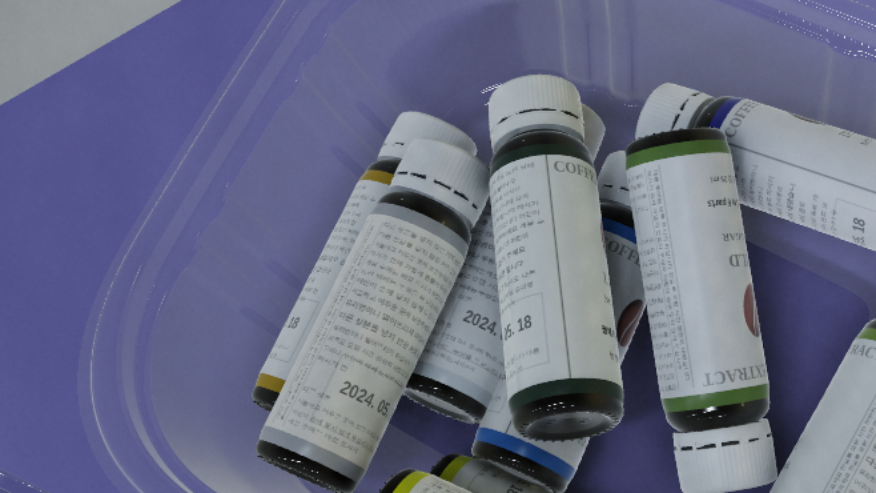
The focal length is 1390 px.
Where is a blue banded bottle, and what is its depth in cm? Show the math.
Pixel: (819, 176)
Endpoints: (813, 229), (845, 130)
Span in pixels = √((845 − 813)² + (229 − 130)²) = 104 px
True span ≈ 2.3 cm
Distance from the camera = focal length × true span / span in pixels = 1390 × 2.3 / 104 = 30.7 cm
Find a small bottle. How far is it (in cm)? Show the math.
Pixel: (345, 391)
Endpoints: (300, 477), (437, 201)
Span in pixels = √((437 − 300)² + (477 − 201)²) = 308 px
True span ≈ 6.4 cm
Distance from the camera = focal length × true span / span in pixels = 1390 × 6.4 / 308 = 28.9 cm
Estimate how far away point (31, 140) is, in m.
0.374
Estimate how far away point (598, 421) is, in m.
0.286
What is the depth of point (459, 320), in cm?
30.9
